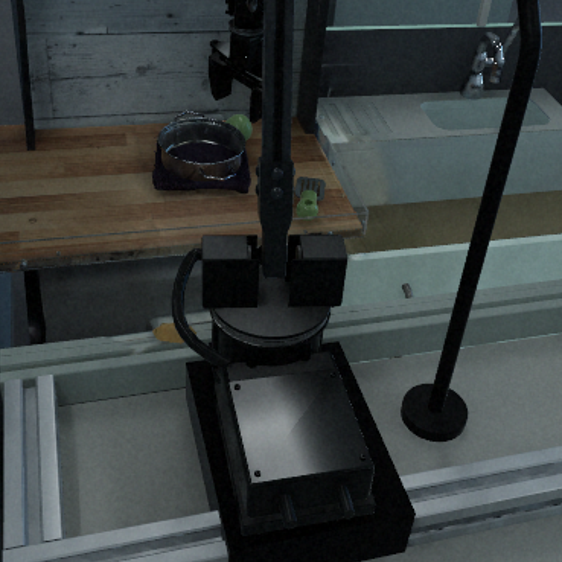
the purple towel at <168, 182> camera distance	35.8 in
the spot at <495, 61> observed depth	40.3 in
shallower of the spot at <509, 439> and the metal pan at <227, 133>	The spot at <509, 439>
